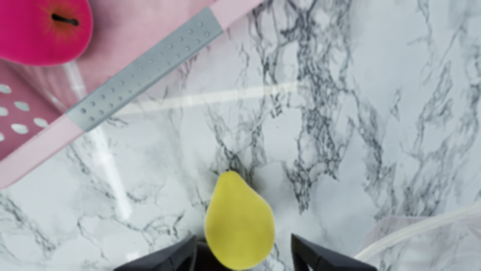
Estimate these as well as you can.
Let me know the depth of point (317, 174). Use inches. Reply in plain English.
Depth: 8.7 inches.
What advance is still needed to bring the fingertips level with point (288, 262) in inches? Reply in plain English.
Point (288, 262) is 3.0 inches ahead.
Find the gripper-frame vertical offset from the pointing axis to point (317, 174). Use inches. Reply in plain English.
I'd say 1.6 inches up.
How much lateral travel brings the tool tip in line with point (142, 113) in inches? Reply in plain English.
Close to 3.5 inches left.
Tell me whether the hand should shift up or down, as the wrist camera sees it, to point at point (142, 113). Reply in plain English.
It has to go up to point at point (142, 113).
Point (142, 113): still ahead of the fingertips after they advance 2 inches in the direction they face? Write 1 for yes and 0 for no.
0
